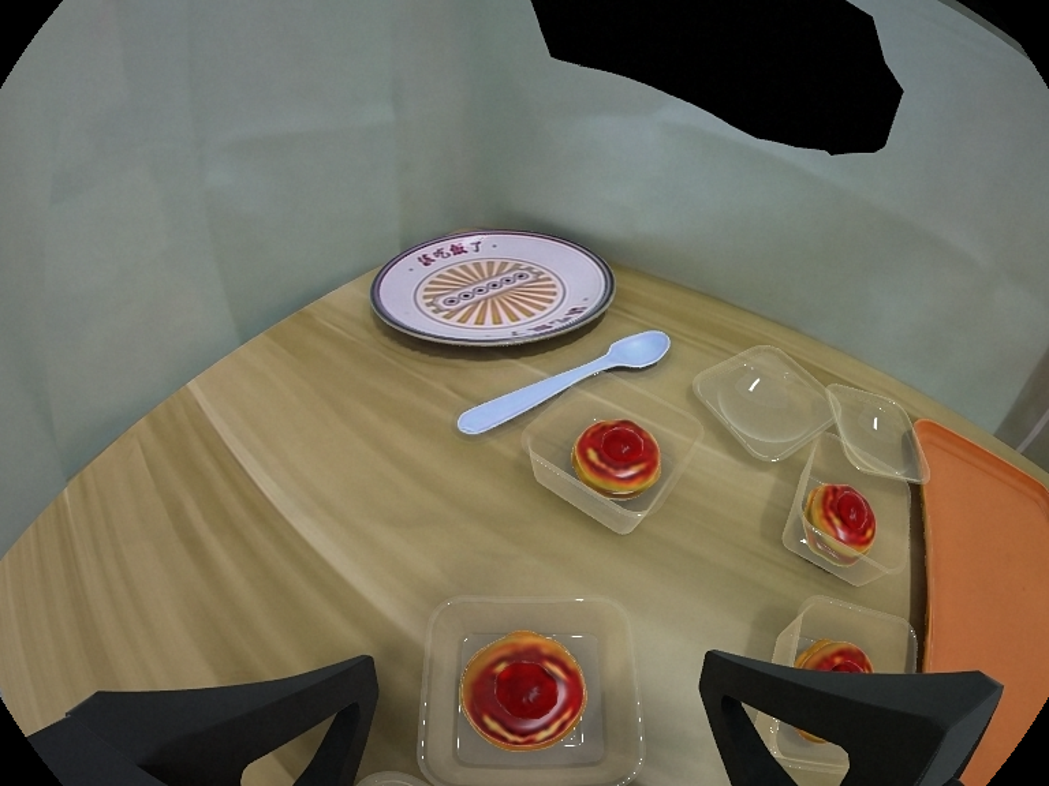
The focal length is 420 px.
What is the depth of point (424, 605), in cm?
15.4
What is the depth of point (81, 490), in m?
0.172
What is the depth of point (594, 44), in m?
0.013
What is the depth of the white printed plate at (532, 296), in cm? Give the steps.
Actual size ~ 19.6 cm
Opposite edges: (370, 287), (616, 287)
Size in the image = 616 - 370 = 246 px
Depth = focal length * actual size / size in the image = 420 * 19.6 / 246 = 33.5 cm
